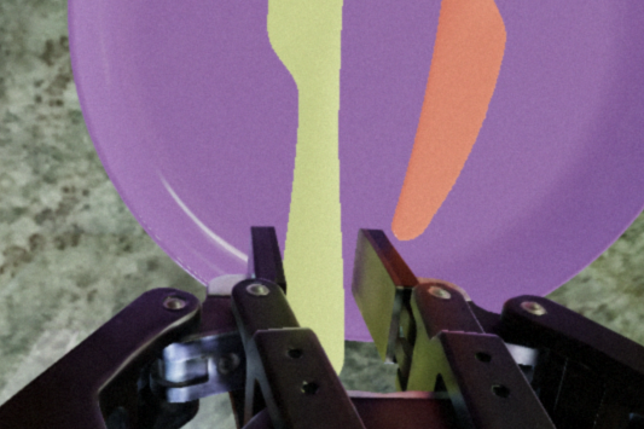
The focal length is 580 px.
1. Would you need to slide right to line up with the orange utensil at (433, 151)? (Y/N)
Y
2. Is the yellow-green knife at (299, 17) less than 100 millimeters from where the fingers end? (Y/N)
Y
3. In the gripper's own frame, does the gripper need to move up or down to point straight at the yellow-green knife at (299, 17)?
up
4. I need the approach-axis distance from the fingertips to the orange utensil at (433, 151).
1.8 centimeters
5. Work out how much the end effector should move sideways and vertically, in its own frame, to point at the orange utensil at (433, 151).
4.0 centimeters to the right, 2.7 centimeters up
